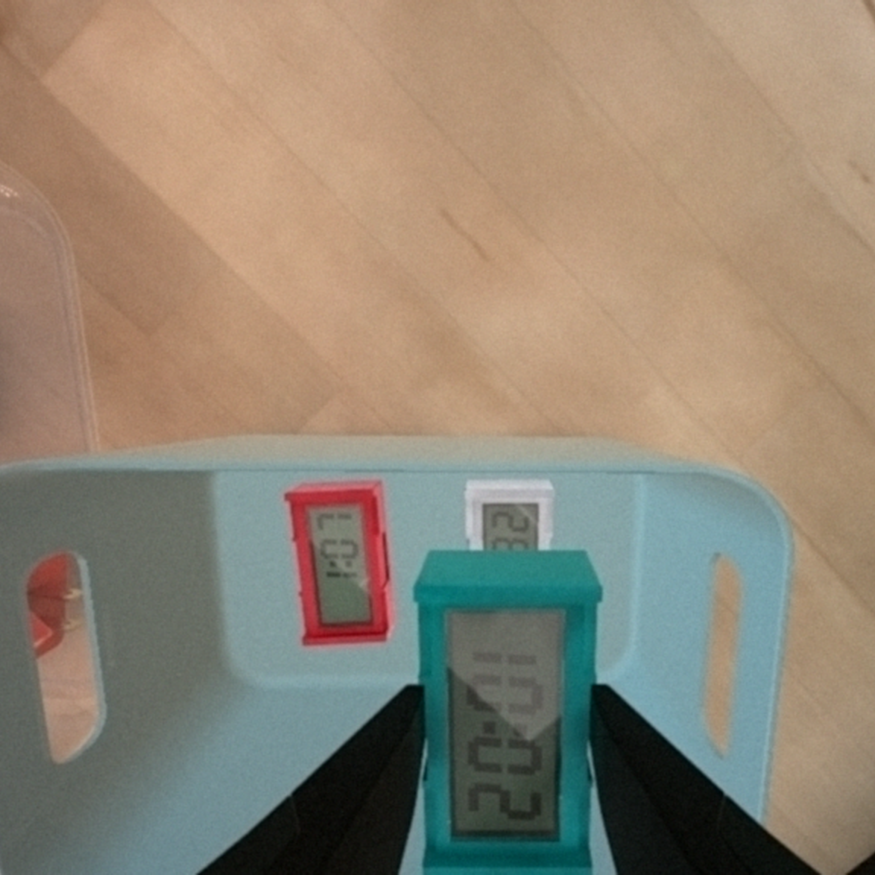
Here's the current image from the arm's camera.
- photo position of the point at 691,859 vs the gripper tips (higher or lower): lower
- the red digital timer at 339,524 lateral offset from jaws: left: 6.4 cm
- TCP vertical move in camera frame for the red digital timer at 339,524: up
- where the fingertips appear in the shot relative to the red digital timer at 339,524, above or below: below
